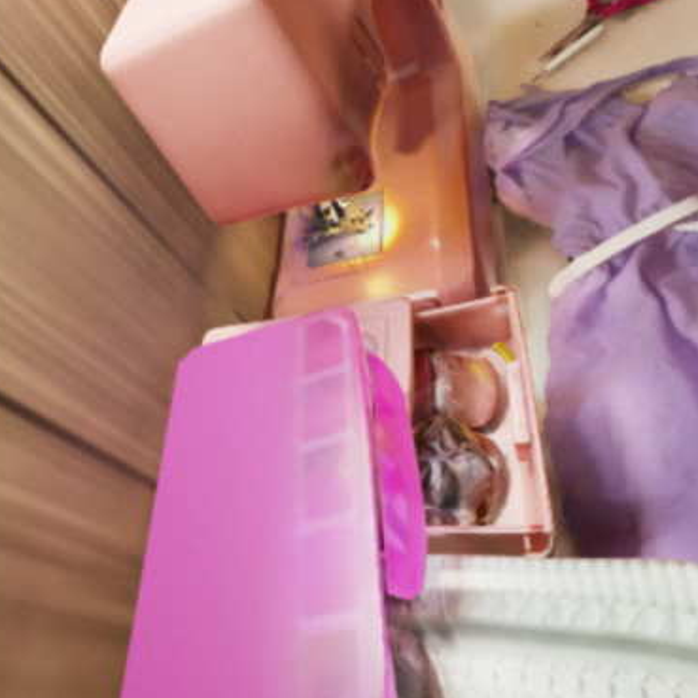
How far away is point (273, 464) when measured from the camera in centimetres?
26.0

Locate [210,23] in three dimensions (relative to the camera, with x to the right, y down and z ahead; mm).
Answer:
(-67, -153, 251)

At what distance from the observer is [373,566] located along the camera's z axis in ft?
0.719

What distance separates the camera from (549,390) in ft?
1.333

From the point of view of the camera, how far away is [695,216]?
42.5 cm

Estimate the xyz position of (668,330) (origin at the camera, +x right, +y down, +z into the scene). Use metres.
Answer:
(0.199, -0.014, 0.393)

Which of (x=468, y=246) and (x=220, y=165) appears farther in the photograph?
(x=468, y=246)

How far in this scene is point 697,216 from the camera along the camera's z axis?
1.394 ft

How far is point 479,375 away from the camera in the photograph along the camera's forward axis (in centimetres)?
31.5

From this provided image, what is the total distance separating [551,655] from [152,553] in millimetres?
169

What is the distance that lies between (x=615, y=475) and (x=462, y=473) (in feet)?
0.431

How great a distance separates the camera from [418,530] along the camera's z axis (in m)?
0.231

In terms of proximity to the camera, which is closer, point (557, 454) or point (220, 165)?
point (220, 165)

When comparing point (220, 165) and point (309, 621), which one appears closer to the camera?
point (309, 621)

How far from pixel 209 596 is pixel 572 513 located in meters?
0.231

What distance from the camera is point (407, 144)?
0.480 meters

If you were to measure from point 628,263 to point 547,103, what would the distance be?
0.738 ft
